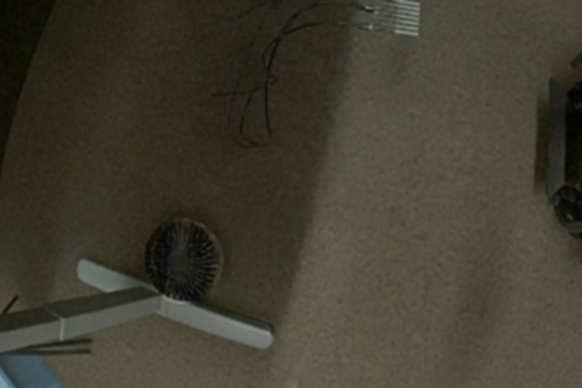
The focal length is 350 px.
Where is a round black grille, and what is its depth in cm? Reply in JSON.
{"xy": [184, 275], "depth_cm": 81.7}
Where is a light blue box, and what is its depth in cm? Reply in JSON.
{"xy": [8, 381], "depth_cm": 81.8}
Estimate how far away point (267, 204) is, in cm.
86.3
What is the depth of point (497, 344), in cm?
67.7
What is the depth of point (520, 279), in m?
0.675
